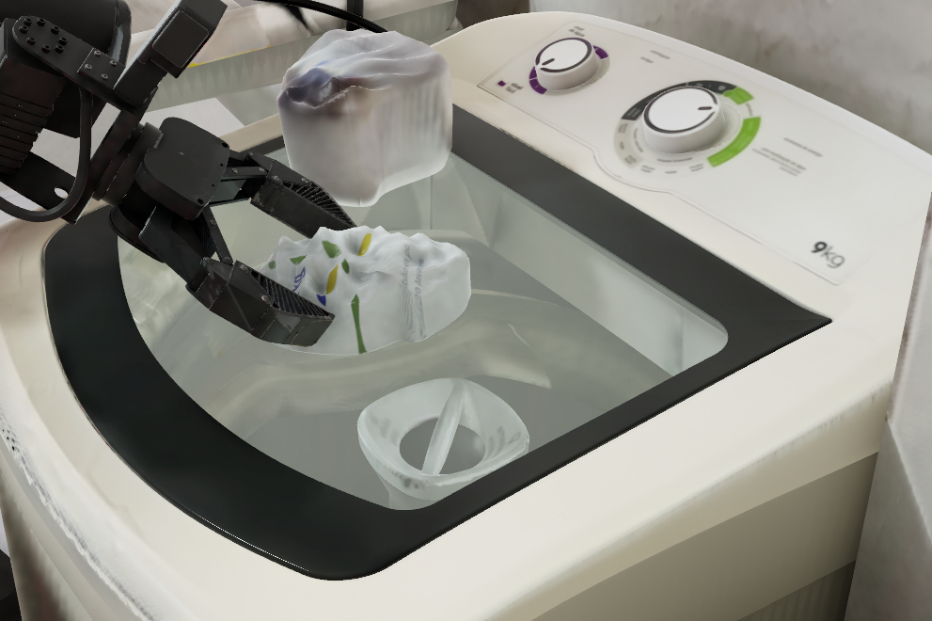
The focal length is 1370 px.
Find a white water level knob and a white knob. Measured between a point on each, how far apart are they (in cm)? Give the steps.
White water level knob: at (576, 62), depth ≈ 112.6 cm
White knob: at (698, 117), depth ≈ 102.0 cm
Gap across the image ≈ 9.0 cm
Depth gap = 112.6 - 102.0 = 10.6 cm
Straight-line distance = sqrt(gap across the image^2 + depth gap^2) = sqrt(9.0^2 + 10.6^2) = 13.9 cm
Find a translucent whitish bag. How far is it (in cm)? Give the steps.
Position in the image: (370, 96)
Edges: (279, 117), (452, 117)
Apparent span = 452 - 279 = 173 px
True span ≈ 13.0 cm
Depth = focal length * true span / apparent span = 1370 * 13.0 / 173 = 102.9 cm
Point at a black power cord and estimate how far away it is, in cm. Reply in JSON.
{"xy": [318, 6], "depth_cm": 133.2}
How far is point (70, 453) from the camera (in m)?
0.857
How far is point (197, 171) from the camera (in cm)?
84.2
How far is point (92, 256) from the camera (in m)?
1.027
